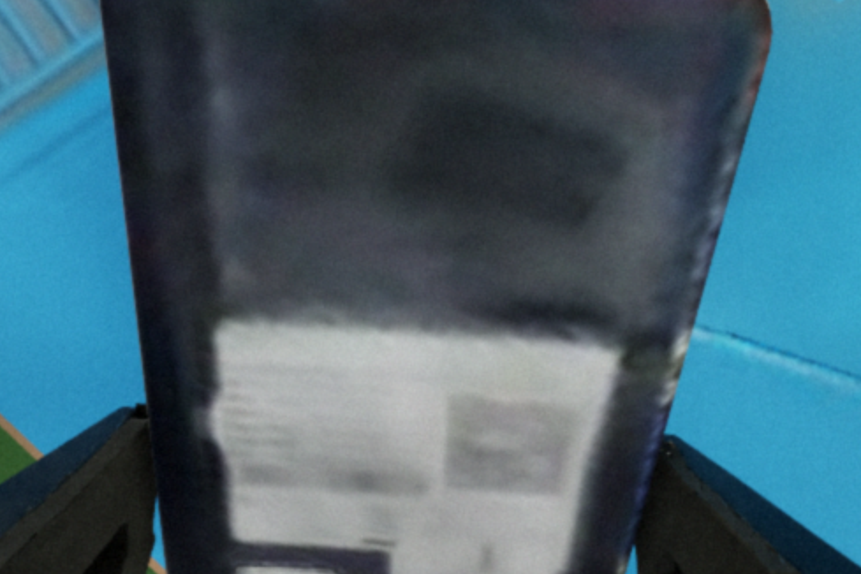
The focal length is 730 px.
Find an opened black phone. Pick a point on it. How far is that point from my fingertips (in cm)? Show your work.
Where the fingertips would meet: pixel (396, 459), depth ≈ 9.5 cm
Opened black phone: pixel (506, 131), depth ≈ 6.8 cm
Forward = object depth − fingertip depth = 6.8 − 9.5 = -2.7 cm
Right of the fingertips ≈ 1.0 cm
Down from the fingertips ≈ -4.1 cm
Total distance = √(forward² + right² + down²) = √((-2.7)² + 1.0² + (-4.1)²) = 5.0 cm
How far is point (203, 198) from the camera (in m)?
0.072
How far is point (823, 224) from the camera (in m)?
0.120
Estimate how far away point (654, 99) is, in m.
0.066
